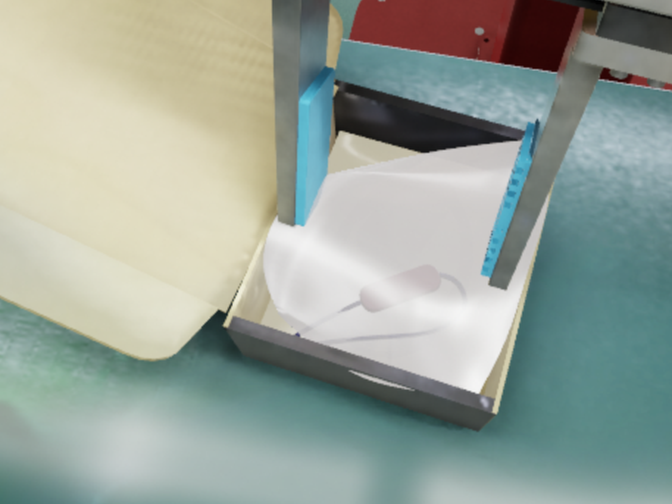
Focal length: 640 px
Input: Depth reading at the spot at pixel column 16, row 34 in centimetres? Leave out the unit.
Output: 20.8
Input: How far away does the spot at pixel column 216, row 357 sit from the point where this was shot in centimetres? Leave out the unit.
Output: 23.6
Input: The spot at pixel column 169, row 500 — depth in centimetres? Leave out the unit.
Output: 21.7
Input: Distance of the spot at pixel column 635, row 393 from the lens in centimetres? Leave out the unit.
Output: 22.2
